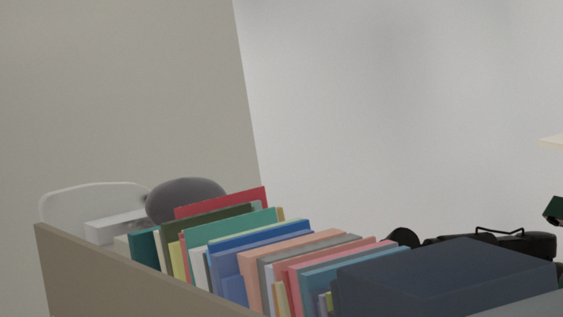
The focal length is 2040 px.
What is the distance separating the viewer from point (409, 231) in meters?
3.95

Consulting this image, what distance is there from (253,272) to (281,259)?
0.05m

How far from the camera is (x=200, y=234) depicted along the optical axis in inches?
132.88

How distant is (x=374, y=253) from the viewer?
300.1 cm

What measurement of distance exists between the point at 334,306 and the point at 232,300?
386 millimetres

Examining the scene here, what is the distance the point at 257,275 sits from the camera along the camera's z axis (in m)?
3.14

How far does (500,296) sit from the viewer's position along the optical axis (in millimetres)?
2586

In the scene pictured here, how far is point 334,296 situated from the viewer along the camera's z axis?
2794 millimetres

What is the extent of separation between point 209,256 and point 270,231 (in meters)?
0.11

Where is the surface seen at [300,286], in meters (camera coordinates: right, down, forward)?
(0.027, 0.188, 2.985)

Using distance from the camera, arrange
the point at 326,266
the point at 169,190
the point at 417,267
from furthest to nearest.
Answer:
the point at 169,190, the point at 326,266, the point at 417,267

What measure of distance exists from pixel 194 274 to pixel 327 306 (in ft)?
1.69

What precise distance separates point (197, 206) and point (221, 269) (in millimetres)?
397

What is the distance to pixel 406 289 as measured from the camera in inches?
102.24

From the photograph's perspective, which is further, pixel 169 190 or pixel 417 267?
pixel 169 190

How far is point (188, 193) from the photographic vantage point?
3.80 m

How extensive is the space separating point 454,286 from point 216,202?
1.05 m

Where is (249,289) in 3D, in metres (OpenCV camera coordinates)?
(-0.050, 0.203, 3.156)

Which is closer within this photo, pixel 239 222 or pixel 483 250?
pixel 483 250

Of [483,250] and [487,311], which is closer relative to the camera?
[487,311]

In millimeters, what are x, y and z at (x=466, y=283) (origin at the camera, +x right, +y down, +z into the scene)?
(234, 158, 2583)

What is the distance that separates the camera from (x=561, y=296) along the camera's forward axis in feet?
8.47

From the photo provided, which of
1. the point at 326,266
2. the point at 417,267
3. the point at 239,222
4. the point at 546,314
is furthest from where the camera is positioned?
the point at 239,222
